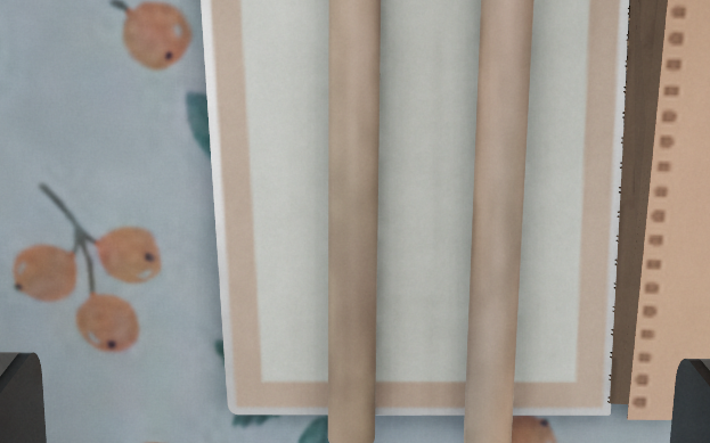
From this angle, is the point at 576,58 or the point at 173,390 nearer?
the point at 576,58

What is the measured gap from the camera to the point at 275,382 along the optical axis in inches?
15.16

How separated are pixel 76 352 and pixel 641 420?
20.7cm

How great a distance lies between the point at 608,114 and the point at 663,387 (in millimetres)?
100

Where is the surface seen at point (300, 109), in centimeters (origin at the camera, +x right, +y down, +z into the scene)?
(-1.8, -3.7, 36.0)

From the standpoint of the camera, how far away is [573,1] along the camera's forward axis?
1.154 feet

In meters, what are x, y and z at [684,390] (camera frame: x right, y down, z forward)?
(0.043, 0.022, 0.143)

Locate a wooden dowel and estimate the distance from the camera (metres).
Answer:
[345, 261], 0.357 metres

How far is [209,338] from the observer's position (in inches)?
15.35

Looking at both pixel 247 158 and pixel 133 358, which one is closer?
pixel 247 158

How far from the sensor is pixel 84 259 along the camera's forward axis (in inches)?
15.03

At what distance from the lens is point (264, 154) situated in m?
0.364

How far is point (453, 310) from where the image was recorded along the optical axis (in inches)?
14.91

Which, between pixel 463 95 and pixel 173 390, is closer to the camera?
pixel 463 95

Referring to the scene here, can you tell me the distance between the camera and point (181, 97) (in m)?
0.367

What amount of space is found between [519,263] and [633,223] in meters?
0.043

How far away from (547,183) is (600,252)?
1.21 inches

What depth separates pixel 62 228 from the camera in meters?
0.379
